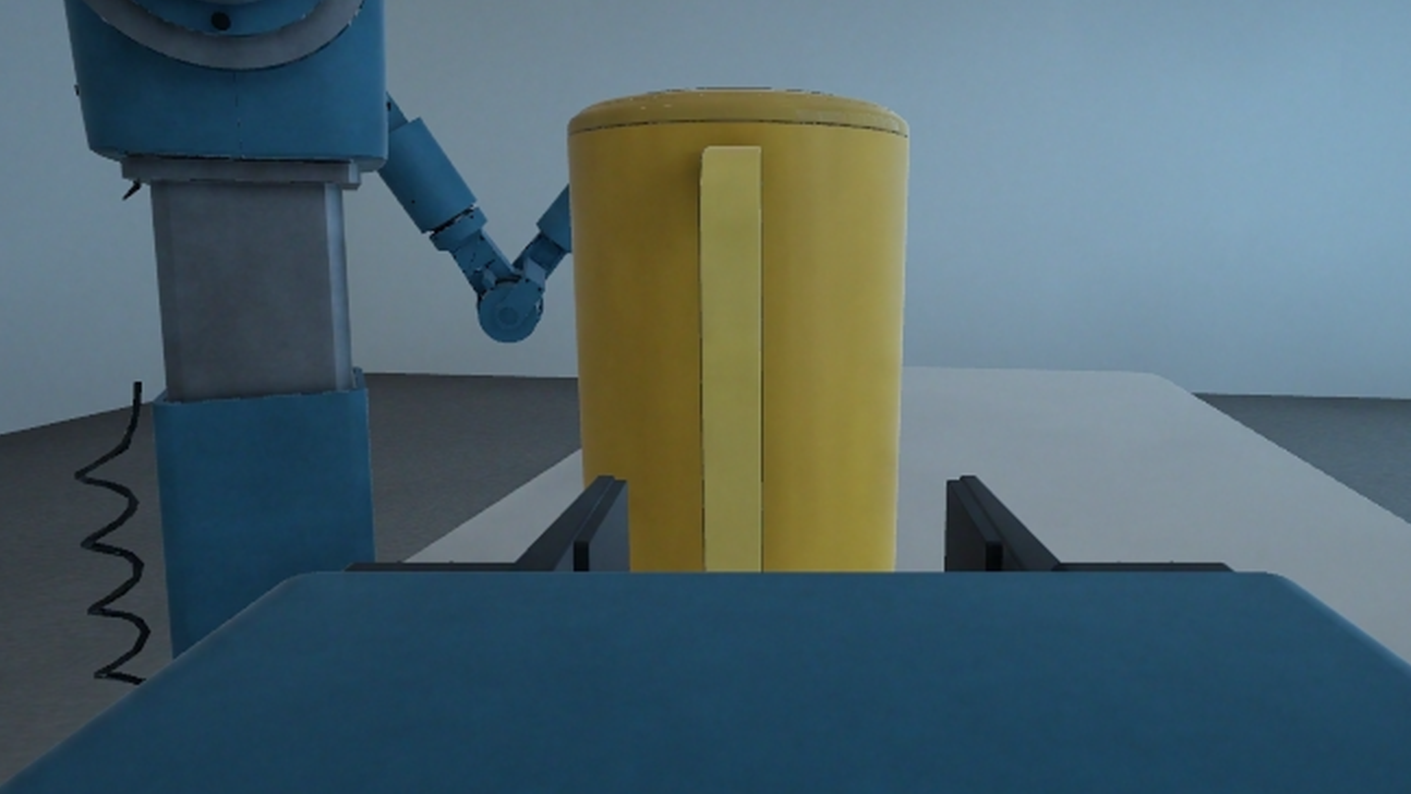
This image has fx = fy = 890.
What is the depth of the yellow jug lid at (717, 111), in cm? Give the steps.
Actual size ≈ 12.3 cm
Edge pixels: (580, 111), (895, 113)
Apparent size = sqrt((895 - 580)^2 + (113 - 111)^2) = 315 px
Depth = focal length * actual size / apparent size = 890 * 12.3 / 315 = 34.8 cm
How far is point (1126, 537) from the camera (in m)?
0.630
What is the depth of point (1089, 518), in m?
0.674
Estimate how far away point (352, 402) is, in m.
0.694
